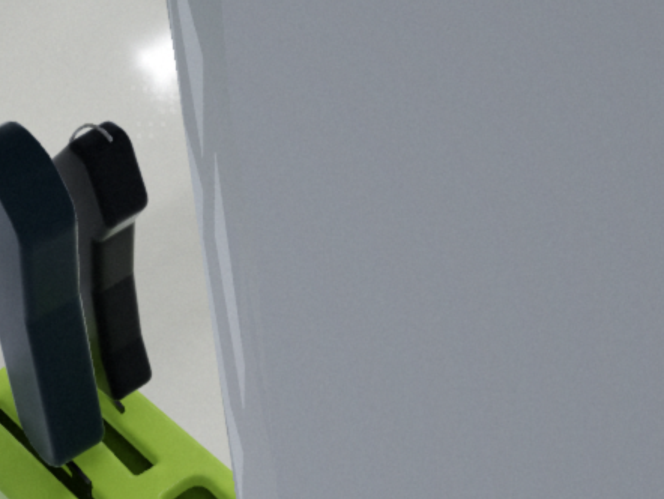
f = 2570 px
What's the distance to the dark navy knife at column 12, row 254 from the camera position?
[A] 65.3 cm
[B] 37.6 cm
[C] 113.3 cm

A

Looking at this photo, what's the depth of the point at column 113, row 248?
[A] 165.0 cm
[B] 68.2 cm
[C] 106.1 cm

B

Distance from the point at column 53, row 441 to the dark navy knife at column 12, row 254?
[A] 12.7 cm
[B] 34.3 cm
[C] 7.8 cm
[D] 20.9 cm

C

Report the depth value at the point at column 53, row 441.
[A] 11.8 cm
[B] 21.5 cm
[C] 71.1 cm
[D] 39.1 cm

C

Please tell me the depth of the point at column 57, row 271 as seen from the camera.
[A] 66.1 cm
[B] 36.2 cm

A

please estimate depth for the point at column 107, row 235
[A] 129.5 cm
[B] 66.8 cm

B

